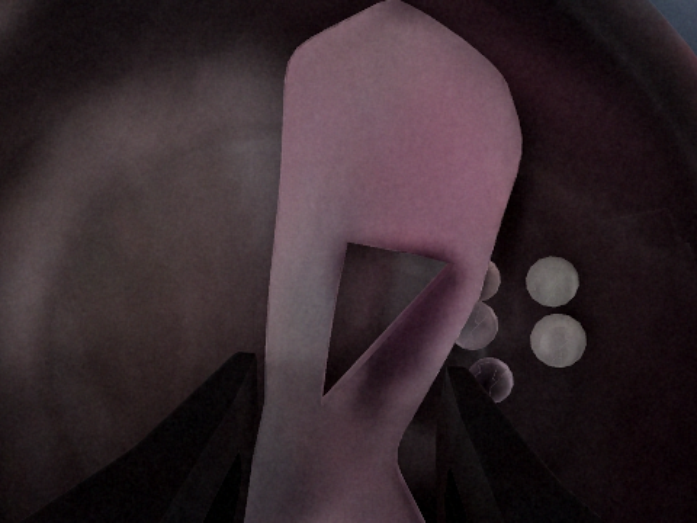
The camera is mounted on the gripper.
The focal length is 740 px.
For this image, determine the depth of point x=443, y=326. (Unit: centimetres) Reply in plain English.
In camera coordinates, point x=443, y=326 has a depth of 10.7 centimetres.
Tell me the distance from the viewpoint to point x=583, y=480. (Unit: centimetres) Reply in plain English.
From the viewpoint of this photo, point x=583, y=480 is 11.7 centimetres away.
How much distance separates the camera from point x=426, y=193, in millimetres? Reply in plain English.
Point x=426, y=193 is at a depth of 103 millimetres.
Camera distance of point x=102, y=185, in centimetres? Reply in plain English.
The camera sees point x=102, y=185 at a depth of 12.7 centimetres.
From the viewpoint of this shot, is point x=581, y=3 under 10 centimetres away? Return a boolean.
True
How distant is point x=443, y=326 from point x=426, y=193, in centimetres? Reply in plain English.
Between point x=426, y=193 and point x=443, y=326, the distance is 1.9 centimetres.
